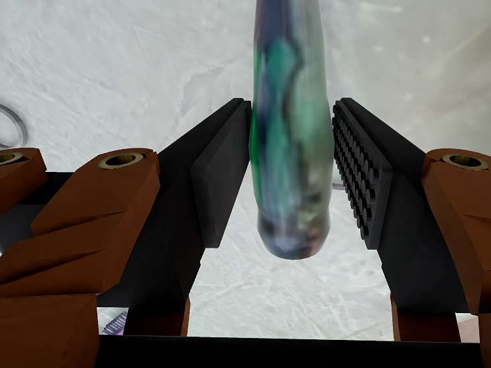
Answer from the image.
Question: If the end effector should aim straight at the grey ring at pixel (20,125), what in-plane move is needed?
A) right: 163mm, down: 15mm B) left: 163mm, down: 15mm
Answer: B

